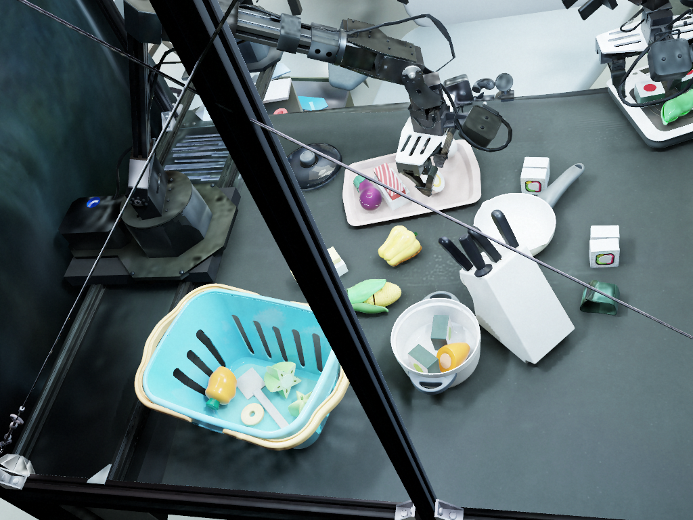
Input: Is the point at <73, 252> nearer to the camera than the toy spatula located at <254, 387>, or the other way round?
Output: toy spatula located at <254, 387>
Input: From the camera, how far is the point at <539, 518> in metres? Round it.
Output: 0.76
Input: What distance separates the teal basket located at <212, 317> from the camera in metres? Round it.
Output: 0.97
